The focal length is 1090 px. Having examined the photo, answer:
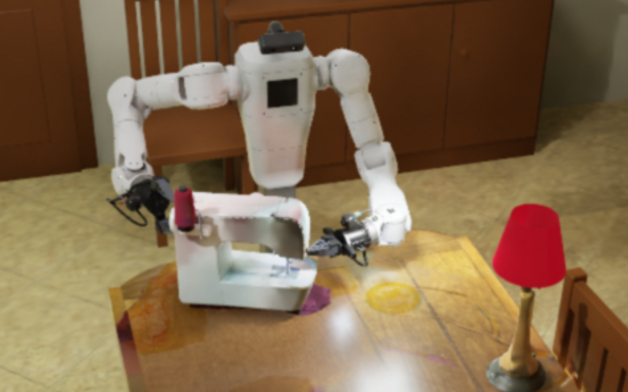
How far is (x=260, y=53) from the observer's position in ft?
10.04

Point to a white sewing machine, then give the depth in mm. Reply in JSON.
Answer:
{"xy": [199, 260], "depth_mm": 2823}

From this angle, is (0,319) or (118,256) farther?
(118,256)

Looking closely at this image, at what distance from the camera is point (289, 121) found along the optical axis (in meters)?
3.13

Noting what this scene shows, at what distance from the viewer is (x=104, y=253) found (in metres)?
4.59

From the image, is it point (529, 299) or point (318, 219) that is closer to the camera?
point (529, 299)

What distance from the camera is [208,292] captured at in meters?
2.87

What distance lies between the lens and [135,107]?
3.21 meters

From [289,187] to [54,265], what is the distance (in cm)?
161.2

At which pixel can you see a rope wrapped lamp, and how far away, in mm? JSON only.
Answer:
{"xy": [533, 257], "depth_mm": 2423}

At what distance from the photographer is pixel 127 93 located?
317.9cm

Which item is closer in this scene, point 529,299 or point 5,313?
point 529,299

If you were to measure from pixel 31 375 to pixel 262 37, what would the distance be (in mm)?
1676

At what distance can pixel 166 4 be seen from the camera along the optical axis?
14.884 feet

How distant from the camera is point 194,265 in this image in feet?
9.29

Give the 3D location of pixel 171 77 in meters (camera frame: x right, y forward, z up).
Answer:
(-0.401, 3.110, 0.334)

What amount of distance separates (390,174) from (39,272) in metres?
1.92

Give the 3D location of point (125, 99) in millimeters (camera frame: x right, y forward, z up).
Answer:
(-543, 3176, 276)

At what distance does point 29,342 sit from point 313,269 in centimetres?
162.3
